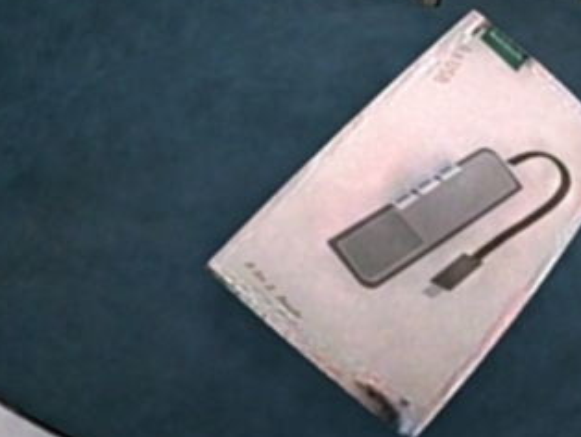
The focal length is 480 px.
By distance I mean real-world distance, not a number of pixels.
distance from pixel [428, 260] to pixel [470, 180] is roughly 4.1 cm
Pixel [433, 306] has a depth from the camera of 18.4 cm.
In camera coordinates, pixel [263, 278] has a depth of 18.8 cm.
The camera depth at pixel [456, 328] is 18.1 cm.
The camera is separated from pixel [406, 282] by 18.6 cm.
